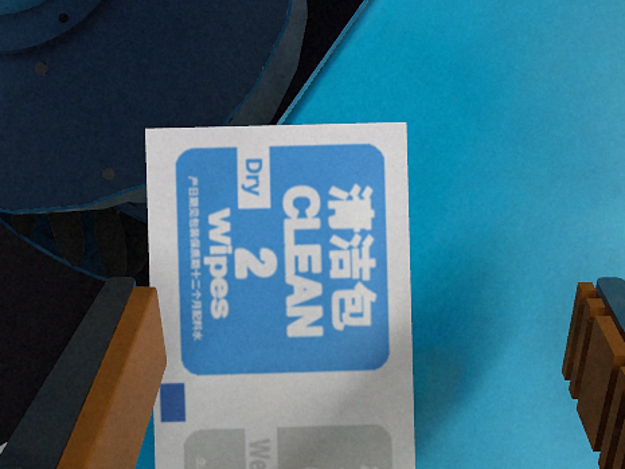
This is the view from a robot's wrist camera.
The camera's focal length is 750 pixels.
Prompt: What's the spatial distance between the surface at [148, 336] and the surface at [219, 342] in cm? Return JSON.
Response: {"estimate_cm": 2.8}

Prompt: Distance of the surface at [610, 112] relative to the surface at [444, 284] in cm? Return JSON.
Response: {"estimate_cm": 4.2}

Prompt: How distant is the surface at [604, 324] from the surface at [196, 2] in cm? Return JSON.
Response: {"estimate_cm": 65.9}

